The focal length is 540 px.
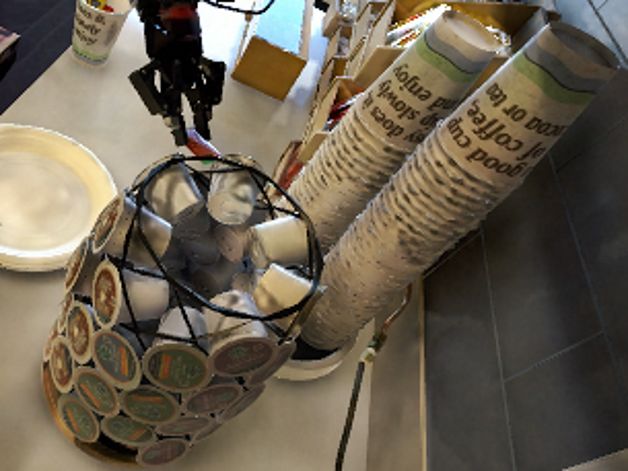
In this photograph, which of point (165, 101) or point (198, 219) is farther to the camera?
point (165, 101)

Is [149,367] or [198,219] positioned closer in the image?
[149,367]

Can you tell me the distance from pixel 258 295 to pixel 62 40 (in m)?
2.212

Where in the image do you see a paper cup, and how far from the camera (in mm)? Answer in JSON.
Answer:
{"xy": [89, 21], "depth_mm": 752}

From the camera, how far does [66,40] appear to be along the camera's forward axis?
7.075 feet

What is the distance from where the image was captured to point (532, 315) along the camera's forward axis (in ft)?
1.835

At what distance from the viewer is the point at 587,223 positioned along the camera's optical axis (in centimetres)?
55.7

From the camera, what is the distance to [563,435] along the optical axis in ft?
1.540

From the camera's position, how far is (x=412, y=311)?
2.401 ft

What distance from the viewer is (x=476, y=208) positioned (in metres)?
0.522

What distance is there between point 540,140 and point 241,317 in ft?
0.923

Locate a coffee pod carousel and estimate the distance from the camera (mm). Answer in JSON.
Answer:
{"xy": [217, 309], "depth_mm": 342}

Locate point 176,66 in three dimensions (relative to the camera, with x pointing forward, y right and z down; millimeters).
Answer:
(632, -169, -206)

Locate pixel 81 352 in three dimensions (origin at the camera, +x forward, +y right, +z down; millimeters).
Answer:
(403, -185, 94)

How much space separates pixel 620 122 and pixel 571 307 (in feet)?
0.624

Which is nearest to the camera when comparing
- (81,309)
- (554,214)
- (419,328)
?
(81,309)

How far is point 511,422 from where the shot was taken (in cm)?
51.7

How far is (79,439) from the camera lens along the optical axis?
0.466 m

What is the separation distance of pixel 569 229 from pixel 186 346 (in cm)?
39.0
